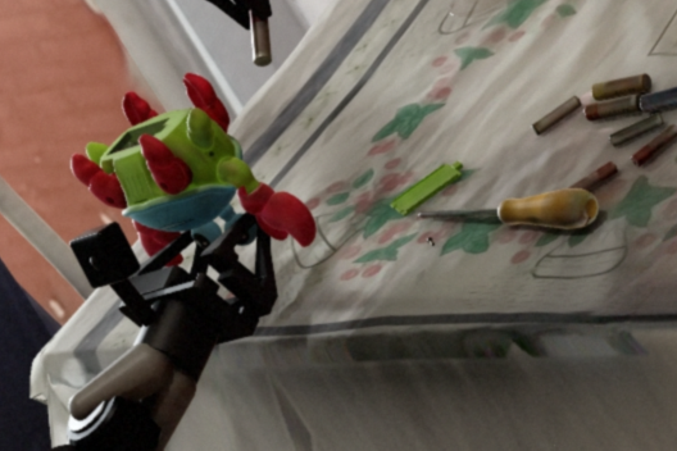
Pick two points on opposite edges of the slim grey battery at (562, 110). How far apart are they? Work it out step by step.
Real size ≈ 4.5 cm
Endpoints: (533, 131), (579, 99)
Size in the image = √((579 − 533)² + (131 − 99)²) = 56 px
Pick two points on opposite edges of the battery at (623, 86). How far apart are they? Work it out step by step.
Real size ≈ 5.1 cm
Endpoints: (591, 93), (651, 81)
Size in the image = √((651 − 591)² + (93 − 81)²) = 61 px
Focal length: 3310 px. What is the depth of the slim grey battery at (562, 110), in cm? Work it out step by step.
Depth = focal length × real size / size in the image = 3310 × 4.5 / 56 = 266.0 cm
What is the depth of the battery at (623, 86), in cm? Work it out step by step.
Depth = focal length × real size / size in the image = 3310 × 5.1 / 61 = 276.7 cm
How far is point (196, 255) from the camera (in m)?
2.617
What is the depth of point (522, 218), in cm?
251.0
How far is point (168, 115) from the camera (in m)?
2.557
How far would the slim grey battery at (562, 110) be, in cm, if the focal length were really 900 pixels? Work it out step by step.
Depth = focal length × real size / size in the image = 900 × 4.5 / 56 = 72.3 cm
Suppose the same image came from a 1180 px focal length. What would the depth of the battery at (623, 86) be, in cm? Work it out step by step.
Depth = focal length × real size / size in the image = 1180 × 5.1 / 61 = 98.7 cm
